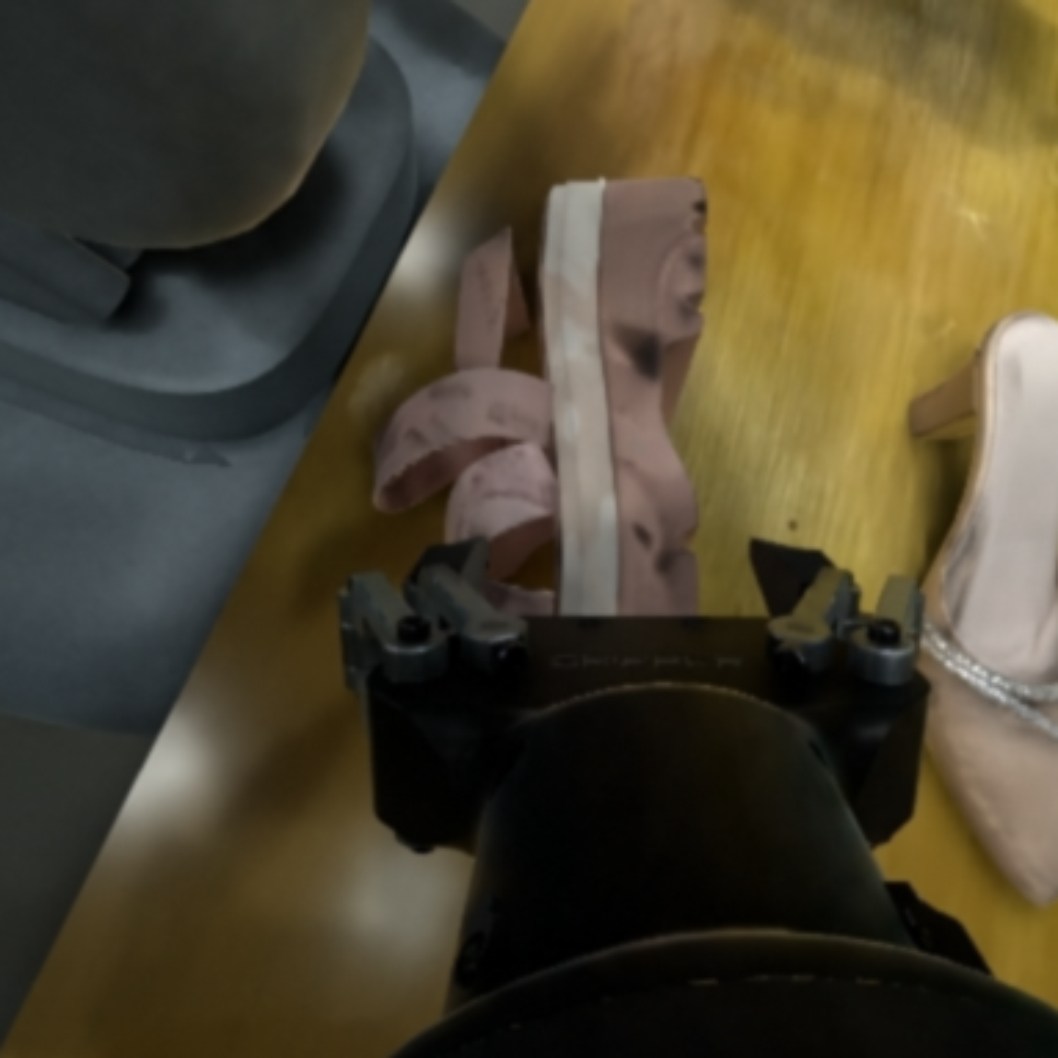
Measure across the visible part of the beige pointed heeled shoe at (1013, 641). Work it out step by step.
Actual size ≈ 25.5 cm
Edges: (980, 345), (1044, 905)
Size in the image = √((1044 - 980)² + (905 - 345)²) = 564 px
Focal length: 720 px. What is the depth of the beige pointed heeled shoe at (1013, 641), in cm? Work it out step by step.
Distance = focal length · actual size / size in the image = 720 · 25.5 / 564 = 32.6 cm
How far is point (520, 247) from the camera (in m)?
0.342
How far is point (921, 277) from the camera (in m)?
0.413
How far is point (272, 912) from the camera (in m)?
0.256
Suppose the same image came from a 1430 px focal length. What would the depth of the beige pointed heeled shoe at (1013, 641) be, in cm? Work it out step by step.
Distance = focal length · actual size / size in the image = 1430 · 25.5 / 564 = 64.7 cm
